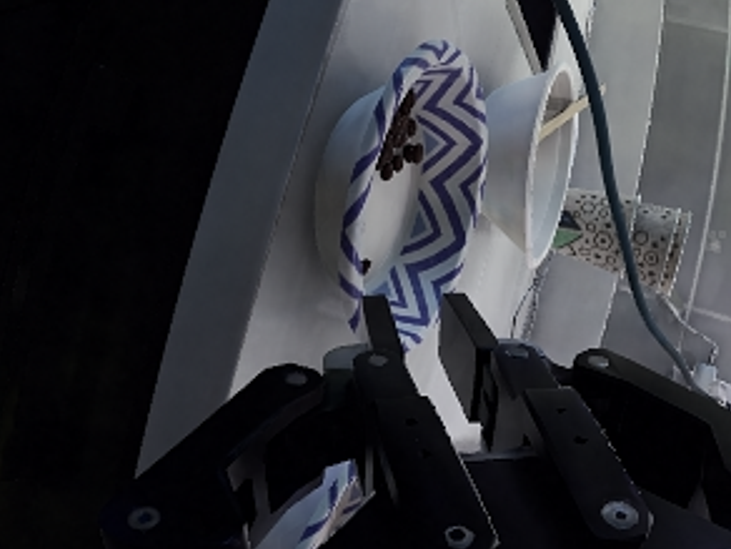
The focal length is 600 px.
Question: From the camera, how far is the point at <361, 532>?
Answer: about 85 millimetres

Question: Estimate the camera's range to the point at <526, 545>.
Answer: about 80 millimetres

Question: The point at <677, 314> — depth?
Answer: about 661 millimetres

Question: distance from camera to the point at <311, 527>?
Answer: about 235 millimetres

Question: The point at <13, 26> vs the point at <552, 304>: is the first one nearer the camera? Answer yes or no.
Answer: yes

Question: Estimate how far from the lens the point at <1, 394> is.
Answer: about 254 millimetres

